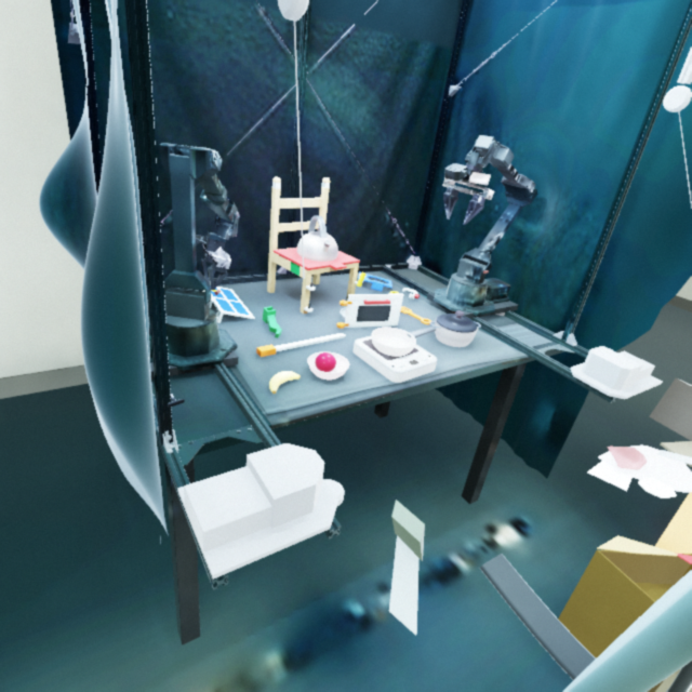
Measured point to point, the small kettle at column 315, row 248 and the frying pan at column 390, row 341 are 1.3 ft apart.
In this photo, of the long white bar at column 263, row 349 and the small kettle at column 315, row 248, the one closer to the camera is the long white bar.
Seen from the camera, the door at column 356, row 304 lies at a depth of 4.4 ft.
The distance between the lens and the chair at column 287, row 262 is 4.6 ft.
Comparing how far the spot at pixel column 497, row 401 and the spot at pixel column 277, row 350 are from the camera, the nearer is the spot at pixel column 277, row 350.
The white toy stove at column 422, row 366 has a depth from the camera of 3.7 ft.
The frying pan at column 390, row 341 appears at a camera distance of 4.1 ft.
